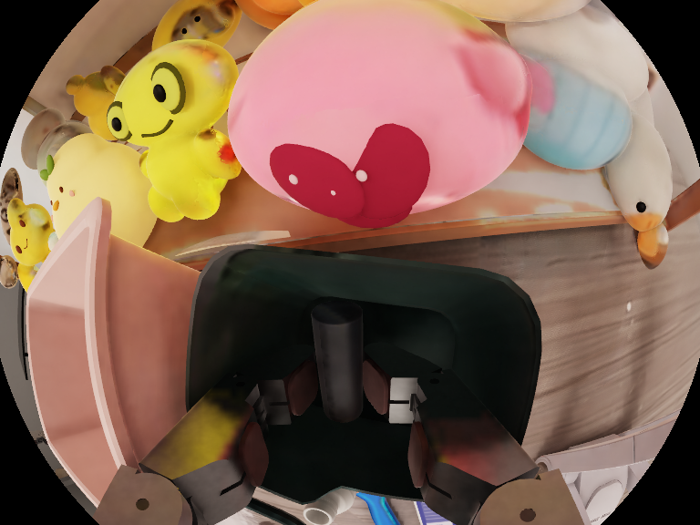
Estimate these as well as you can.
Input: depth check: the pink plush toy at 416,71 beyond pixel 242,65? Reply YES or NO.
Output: NO
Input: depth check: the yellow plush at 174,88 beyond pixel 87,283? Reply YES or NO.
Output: YES
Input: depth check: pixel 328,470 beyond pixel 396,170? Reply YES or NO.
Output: YES
